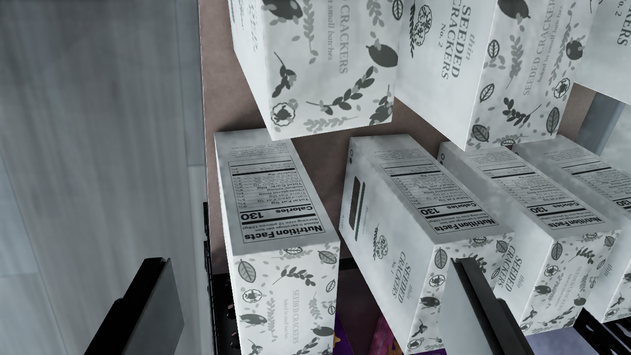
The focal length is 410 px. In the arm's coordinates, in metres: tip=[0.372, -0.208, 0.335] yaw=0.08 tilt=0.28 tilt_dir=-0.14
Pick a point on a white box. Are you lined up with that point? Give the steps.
White box: pixel (283, 254)
Going straight down, the gripper lands at: (234, 65)
Gap right in the image: about 0.004 m
Gap up in the image: about -0.066 m
Image right, in the arm's axes = (cos(yaw), sin(yaw)) = (cos(0.08), sin(0.08)) = (0.997, 0.080)
Image up, in the arm's axes = (-sin(yaw), cos(yaw)) = (-0.080, 0.997)
Move = gap right * image right + gap up * image up = 0.004 * (0.997, 0.080) + (-0.066) * (-0.080, 0.997) = (0.009, -0.065) m
New position = tip + move = (0.372, -0.208) + (0.009, -0.065) = (0.381, -0.273) m
Length of the move = sqrt(0.009^2 + (-0.065)^2) = 0.066 m
Lined up (within 0.02 m)? 0.066 >= 0.02, so no
